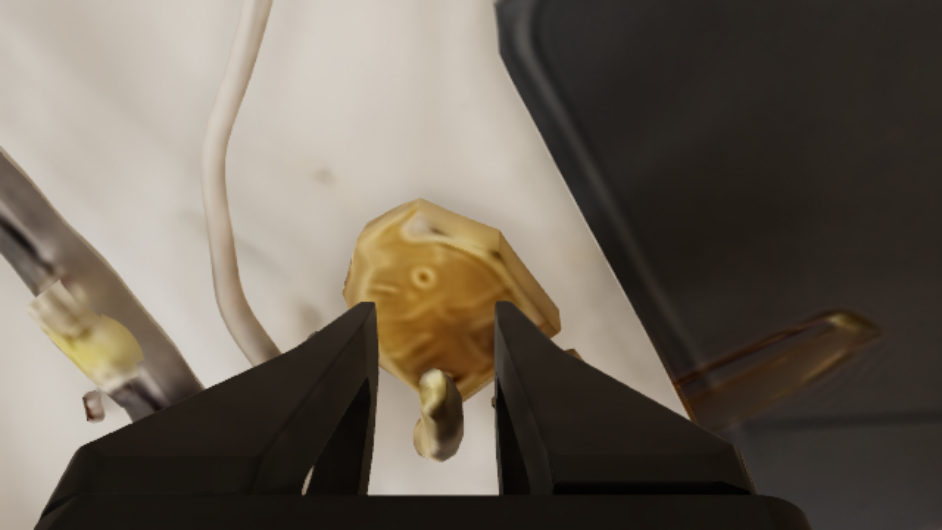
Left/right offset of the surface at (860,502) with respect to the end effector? 9.2 centimeters right.
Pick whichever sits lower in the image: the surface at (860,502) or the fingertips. The surface at (860,502).
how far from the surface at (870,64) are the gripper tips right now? About 8.6 centimeters.
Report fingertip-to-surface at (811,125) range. About 7.4 centimeters.
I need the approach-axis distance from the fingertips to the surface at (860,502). About 1.3 centimeters.
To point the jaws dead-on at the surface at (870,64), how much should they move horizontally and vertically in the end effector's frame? 7.2 centimeters right and 4.5 centimeters up.
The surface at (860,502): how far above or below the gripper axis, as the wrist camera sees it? 5.5 centimeters down.
